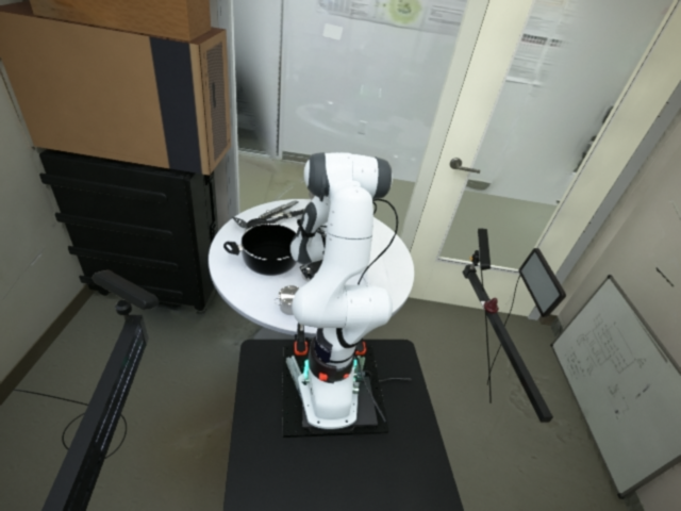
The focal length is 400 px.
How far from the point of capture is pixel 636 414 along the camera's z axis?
6.012 feet

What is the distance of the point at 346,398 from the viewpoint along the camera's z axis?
110.1 centimetres

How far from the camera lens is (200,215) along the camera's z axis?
2003 millimetres

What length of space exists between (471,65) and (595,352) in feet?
5.415

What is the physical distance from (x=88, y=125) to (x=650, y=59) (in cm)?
241.5

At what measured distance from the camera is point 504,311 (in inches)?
106.77

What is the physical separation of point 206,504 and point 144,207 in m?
1.345

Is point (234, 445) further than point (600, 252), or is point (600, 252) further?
point (600, 252)

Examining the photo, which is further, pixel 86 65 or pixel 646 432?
pixel 646 432

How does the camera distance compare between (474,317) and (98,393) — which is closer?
(98,393)

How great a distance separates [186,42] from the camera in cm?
144.4

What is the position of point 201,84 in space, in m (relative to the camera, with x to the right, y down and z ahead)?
(-0.535, -0.658, 1.524)

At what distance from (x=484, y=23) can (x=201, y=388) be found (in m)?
2.144

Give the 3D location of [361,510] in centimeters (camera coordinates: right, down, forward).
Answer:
(5.2, 63.7, 98.8)

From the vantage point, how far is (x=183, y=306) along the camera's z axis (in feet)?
7.907

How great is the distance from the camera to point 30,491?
1.581 meters

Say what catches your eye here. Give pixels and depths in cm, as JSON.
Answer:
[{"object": "black pot", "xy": [270, 241], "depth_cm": 176.3}]

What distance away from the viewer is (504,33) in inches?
66.64
